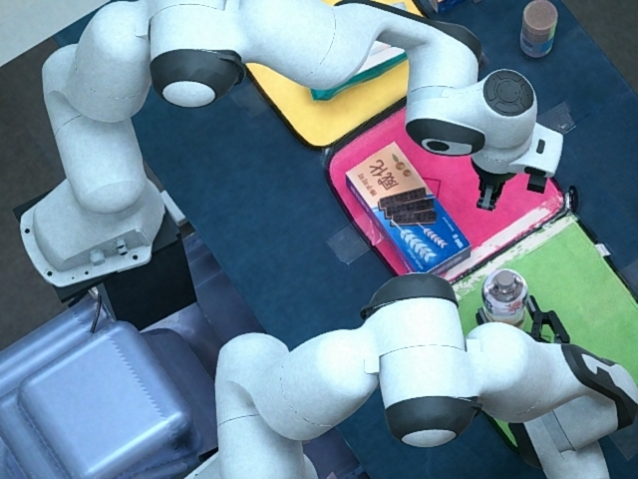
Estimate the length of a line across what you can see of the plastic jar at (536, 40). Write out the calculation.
Real size: about 5.0 cm
Edge pixels: (520, 37), (552, 43)
Apparent size = sqrt((552 - 520)^2 + (43 - 37)^2) = 33 px
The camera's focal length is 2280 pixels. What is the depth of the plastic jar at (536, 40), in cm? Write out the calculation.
Distance = focal length * real size / apparent size = 2280 * 5.0 / 33 = 345.5 cm
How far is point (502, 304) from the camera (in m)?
3.292
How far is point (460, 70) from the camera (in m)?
3.129
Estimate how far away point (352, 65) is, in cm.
298.1
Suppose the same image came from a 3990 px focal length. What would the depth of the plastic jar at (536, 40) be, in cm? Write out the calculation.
Distance = focal length * real size / apparent size = 3990 * 5.0 / 33 = 604.5 cm
